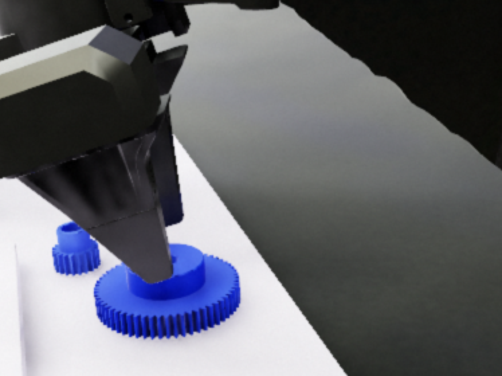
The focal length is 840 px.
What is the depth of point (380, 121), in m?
0.614
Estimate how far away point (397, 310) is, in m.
0.357
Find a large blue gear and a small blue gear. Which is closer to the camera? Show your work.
Large blue gear: pixel (197, 304), depth ≈ 33.6 cm
Small blue gear: pixel (78, 250), depth ≈ 38.8 cm
Depths: 33.6 < 38.8
Answer: large blue gear
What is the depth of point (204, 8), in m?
1.165
